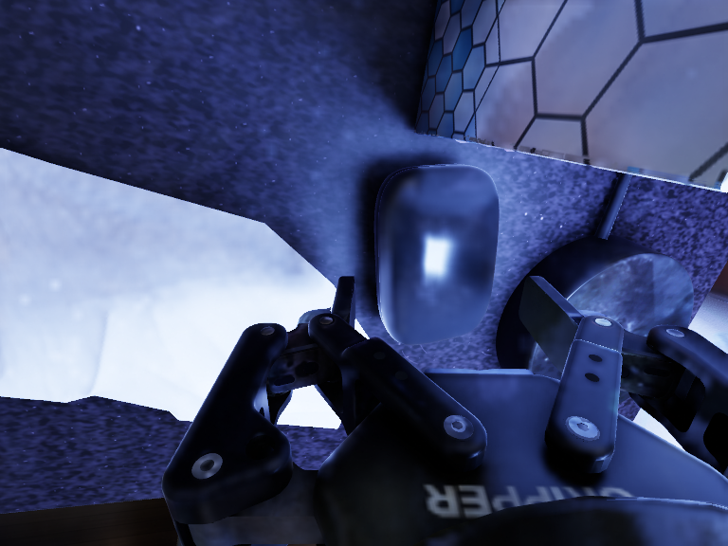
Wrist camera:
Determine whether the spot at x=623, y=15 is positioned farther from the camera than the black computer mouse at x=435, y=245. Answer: Nope.
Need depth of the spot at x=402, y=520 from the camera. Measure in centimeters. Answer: 6.2 centimeters.
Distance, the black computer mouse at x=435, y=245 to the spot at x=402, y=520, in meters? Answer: 0.112 meters.
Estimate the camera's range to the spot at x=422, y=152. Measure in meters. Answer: 0.172 meters.
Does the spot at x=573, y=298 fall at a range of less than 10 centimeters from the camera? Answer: Nope.
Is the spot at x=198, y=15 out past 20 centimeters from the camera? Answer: Nope.
